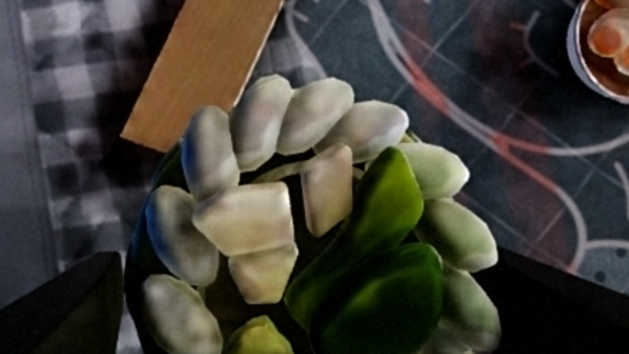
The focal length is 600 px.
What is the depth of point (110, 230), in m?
0.196
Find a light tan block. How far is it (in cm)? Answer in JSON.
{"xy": [243, 6], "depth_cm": 18.3}
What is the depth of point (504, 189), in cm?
20.1
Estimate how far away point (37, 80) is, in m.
0.195
